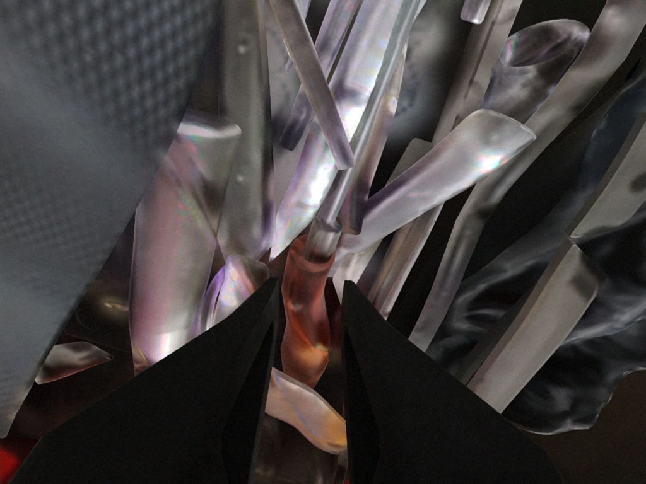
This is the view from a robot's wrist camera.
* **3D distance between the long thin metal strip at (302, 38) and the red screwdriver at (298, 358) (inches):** 4.4
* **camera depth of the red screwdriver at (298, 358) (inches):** 5.4
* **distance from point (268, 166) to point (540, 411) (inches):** 5.9
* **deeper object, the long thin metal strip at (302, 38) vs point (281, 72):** point (281, 72)
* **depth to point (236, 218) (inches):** 4.0
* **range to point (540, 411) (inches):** 5.5
